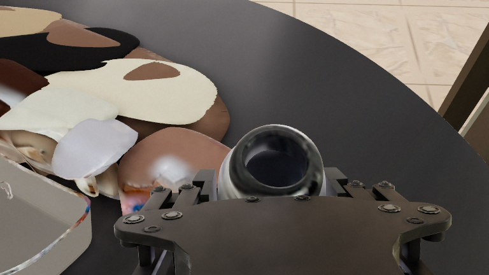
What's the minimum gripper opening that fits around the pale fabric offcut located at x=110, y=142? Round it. About 6 cm across.
